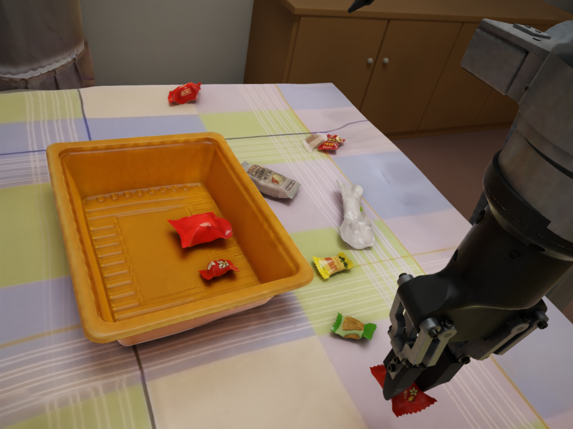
Operator: At what distance from the camera does the red packet at [214, 225] appear? (in centimeters) Round it.
Robot: 49 centimetres.
Operator: What's the distance to the yellow wrapped candy at [328, 269] from the camera position? (in centimeters) Round it.
Robot: 50 centimetres.
Operator: I'd like the distance from the camera to pixel [505, 256]. (in centimeters) Round it.
Robot: 22 centimetres.
Operator: What is the direct line distance between the green wrapped candy at [350, 329] and the red packet at [214, 225]? (in centimeters) Round it.
Robot: 18 centimetres.
Operator: Determine whether pixel [561, 143] is positioned farther from the camera than pixel [382, 2]. True or false?
Robot: False.
